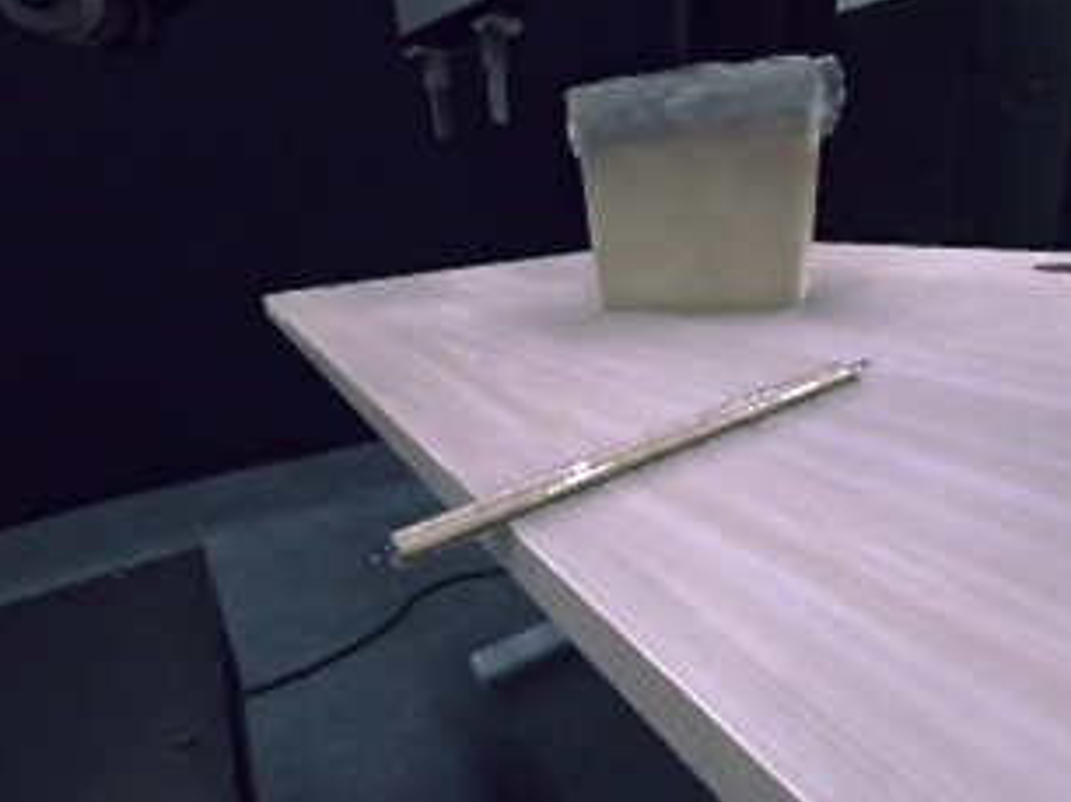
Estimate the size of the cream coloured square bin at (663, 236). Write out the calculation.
True size ≈ 14.7 cm
Opposite edges: (588, 222), (811, 222)
Size in pixels = 811 - 588 = 223 px
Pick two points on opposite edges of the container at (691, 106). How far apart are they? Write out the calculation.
True size ≈ 16.8 cm
Opposite edges: (567, 116), (842, 96)
Size in pixels = sqrt((842 - 567)^2 + (116 - 96)^2) = 276 px
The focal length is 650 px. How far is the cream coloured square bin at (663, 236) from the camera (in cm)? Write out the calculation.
Distance from the camera = focal length * true size / size in pixels = 650 * 14.7 / 223 = 42.8 cm
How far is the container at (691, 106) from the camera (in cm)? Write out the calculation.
Distance from the camera = focal length * true size / size in pixels = 650 * 16.8 / 276 = 39.6 cm
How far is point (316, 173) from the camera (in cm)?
127.2
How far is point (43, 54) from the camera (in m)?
1.052
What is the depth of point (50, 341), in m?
1.144
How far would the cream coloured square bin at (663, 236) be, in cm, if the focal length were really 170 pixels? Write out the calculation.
Distance from the camera = focal length * true size / size in pixels = 170 * 14.7 / 223 = 11.2 cm
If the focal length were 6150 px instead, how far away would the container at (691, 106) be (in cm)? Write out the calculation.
Distance from the camera = focal length * true size / size in pixels = 6150 * 16.8 / 276 = 374.3 cm
